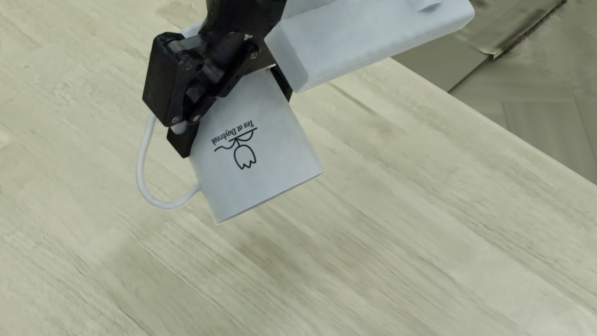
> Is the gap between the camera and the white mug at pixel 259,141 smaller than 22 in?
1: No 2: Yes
1
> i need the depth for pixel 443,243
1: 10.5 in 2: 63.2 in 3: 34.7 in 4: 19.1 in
3
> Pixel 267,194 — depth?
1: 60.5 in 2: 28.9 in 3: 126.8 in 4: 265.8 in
2
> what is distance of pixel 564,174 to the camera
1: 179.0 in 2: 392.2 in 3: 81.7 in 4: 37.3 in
4
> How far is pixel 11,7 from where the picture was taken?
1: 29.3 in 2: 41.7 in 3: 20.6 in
2
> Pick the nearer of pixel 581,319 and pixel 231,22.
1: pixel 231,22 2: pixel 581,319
1
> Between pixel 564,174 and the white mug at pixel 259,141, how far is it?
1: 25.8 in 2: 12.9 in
2
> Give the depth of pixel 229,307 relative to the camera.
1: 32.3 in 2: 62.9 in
1
